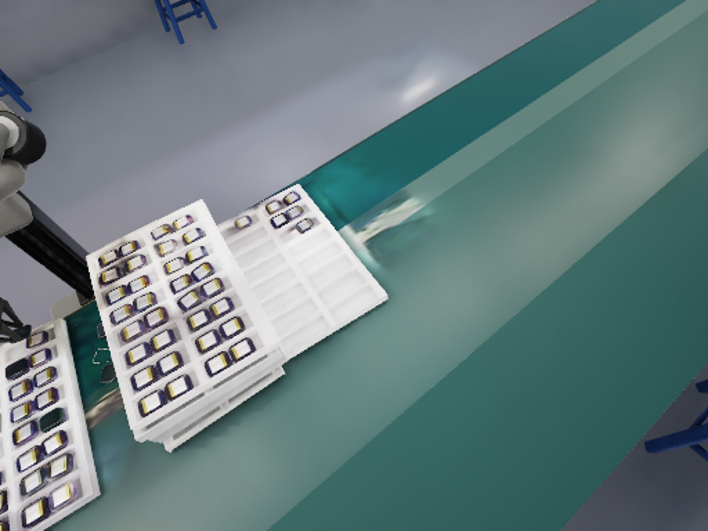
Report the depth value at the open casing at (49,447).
~31.0 inches.
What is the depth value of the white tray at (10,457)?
~31.0 inches.
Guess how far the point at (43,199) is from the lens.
~89.7 inches.
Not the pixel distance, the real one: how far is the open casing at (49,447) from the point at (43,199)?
~80.0 inches.
